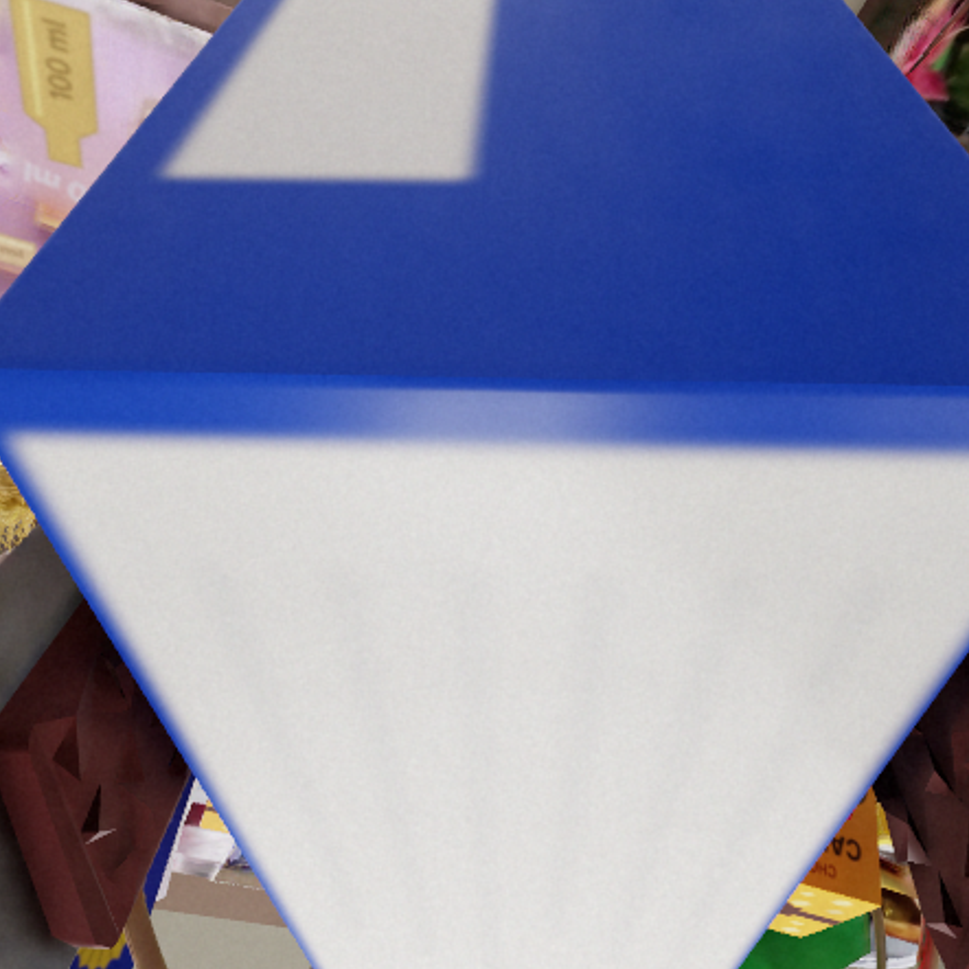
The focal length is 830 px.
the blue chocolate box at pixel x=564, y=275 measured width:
2.0 inches
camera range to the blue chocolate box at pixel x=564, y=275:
1.3 inches
